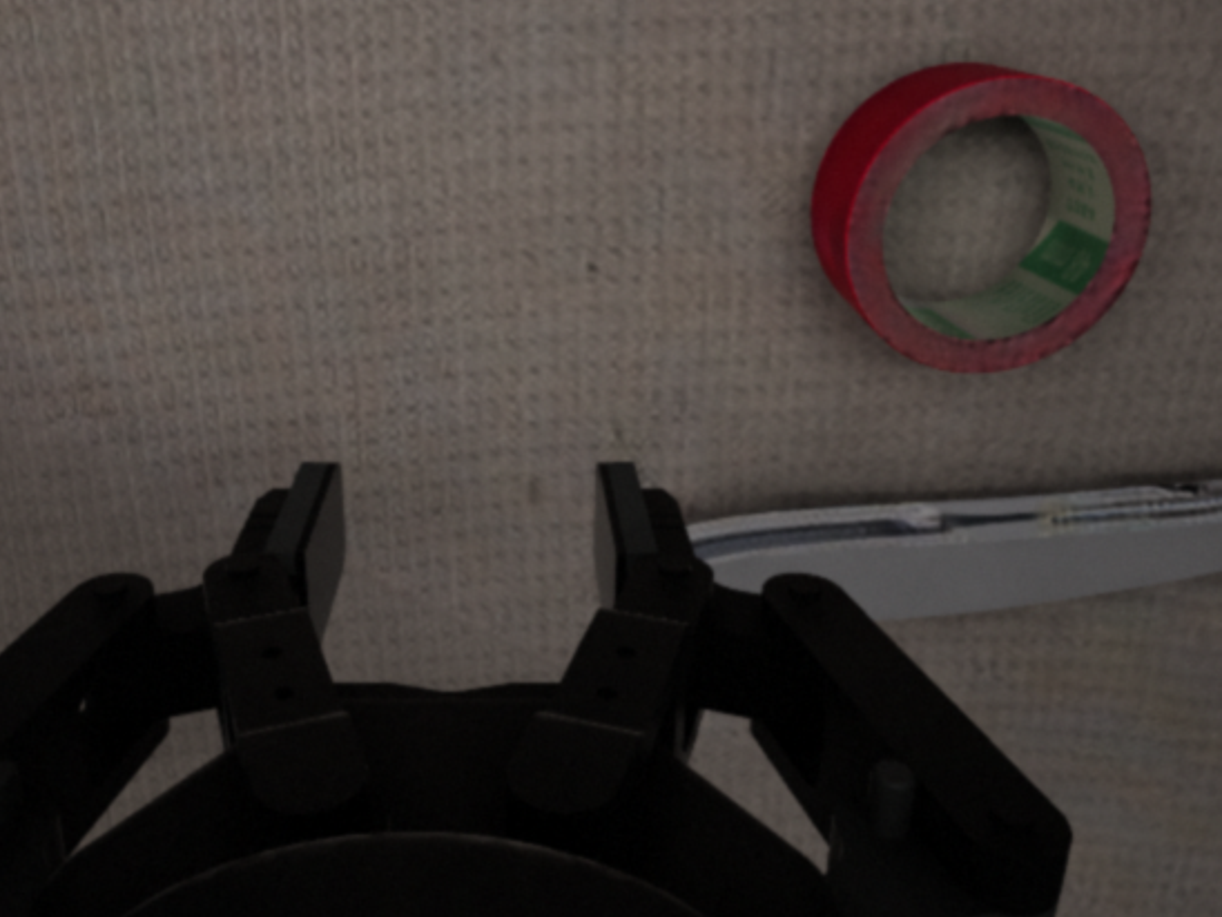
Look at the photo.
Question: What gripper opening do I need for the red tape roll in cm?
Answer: 10.8 cm

